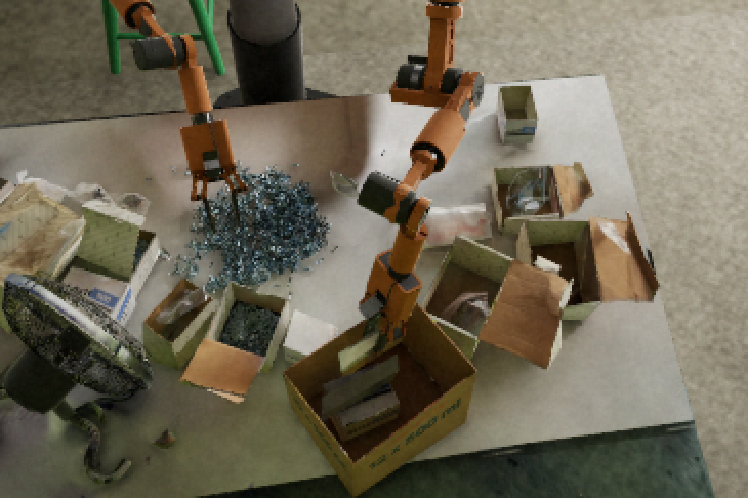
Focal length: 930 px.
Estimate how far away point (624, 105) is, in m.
3.207
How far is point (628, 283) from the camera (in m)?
1.902
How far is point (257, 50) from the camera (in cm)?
198.9
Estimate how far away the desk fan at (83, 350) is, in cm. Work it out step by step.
Physical size ≈ 20.4 cm
Opposite edges: (35, 413), (110, 316)
Size in pixels = √((110 - 35)² + (413 - 316)²) = 123 px
Depth = focal length · physical size / size in pixels = 930 · 20.4 / 123 = 154.2 cm
